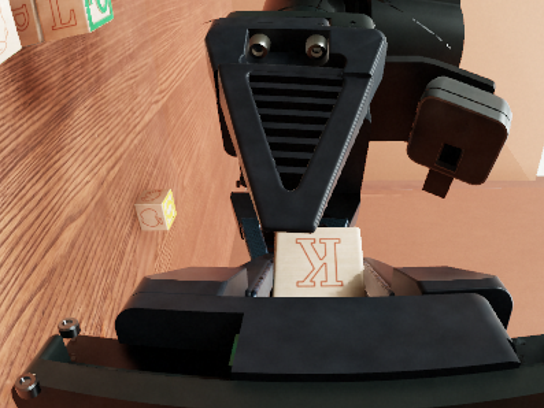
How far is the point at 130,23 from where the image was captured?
1.196 feet

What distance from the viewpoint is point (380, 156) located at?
1.037 metres

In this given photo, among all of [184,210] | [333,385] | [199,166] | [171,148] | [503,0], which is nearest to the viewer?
[333,385]

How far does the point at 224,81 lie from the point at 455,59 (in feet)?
0.542

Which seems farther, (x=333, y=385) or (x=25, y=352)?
(x=25, y=352)

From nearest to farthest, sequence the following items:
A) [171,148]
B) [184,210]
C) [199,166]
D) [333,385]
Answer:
[333,385], [171,148], [184,210], [199,166]

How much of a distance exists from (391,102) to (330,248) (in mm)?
99

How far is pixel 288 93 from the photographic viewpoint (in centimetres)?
13.6

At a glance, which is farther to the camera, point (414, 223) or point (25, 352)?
point (414, 223)

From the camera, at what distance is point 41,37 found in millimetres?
188

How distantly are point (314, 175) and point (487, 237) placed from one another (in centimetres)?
81.5

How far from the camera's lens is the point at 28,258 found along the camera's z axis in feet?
0.738

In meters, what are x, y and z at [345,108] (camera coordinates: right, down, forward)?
(0.023, -0.030, 0.131)

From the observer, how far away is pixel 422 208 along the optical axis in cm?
91.3

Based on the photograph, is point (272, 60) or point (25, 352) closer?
point (272, 60)

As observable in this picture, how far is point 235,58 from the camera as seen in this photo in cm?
14.0

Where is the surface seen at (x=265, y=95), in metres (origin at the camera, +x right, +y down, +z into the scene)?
(-0.003, -0.036, 0.137)

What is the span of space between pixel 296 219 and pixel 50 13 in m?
0.169

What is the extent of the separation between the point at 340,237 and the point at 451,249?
72.5 cm

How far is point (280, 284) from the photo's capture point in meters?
0.133

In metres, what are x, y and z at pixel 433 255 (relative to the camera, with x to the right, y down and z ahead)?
(0.313, 0.100, 0.776)

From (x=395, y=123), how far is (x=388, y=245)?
636 mm

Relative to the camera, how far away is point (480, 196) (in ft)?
3.071
